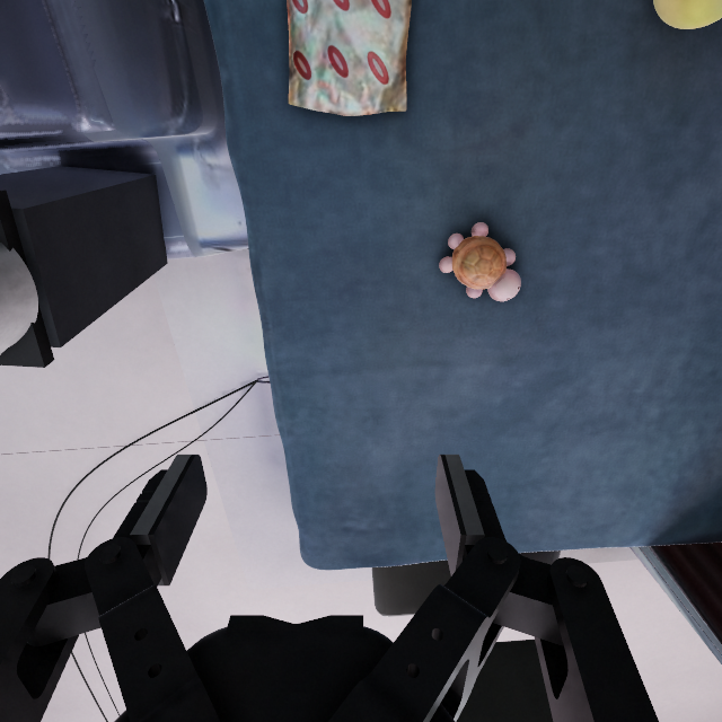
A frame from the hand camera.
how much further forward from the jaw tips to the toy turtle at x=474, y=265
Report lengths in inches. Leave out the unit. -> 10.5
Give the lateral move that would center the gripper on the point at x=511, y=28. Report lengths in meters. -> 0.133 to the right
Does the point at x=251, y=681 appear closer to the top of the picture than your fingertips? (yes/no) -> no
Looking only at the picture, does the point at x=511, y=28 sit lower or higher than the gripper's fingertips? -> higher
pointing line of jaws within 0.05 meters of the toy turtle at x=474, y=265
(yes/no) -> no
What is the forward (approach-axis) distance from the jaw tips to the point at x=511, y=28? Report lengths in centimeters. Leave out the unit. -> 28.9
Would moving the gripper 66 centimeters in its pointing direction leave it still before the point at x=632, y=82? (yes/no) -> no
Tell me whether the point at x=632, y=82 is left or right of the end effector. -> right
